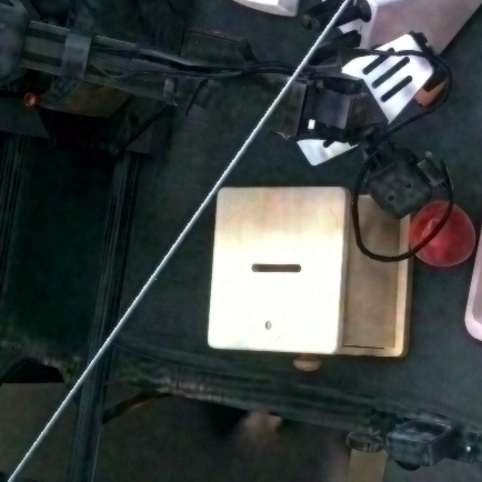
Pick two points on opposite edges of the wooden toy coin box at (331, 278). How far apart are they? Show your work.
Physical size ≈ 18.6 cm
Edges: (212, 272), (411, 283)
Size in the image = √((411 − 212)² + (283 − 272)²) = 199 px
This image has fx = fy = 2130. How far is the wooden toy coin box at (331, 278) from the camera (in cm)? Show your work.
Depth = focal length × physical size / size in the image = 2130 × 18.6 / 199 = 199.1 cm
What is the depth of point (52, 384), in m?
3.272
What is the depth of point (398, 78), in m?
1.852
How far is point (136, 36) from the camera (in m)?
2.163
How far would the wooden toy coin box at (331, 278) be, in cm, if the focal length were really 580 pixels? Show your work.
Depth = focal length × physical size / size in the image = 580 × 18.6 / 199 = 54.2 cm
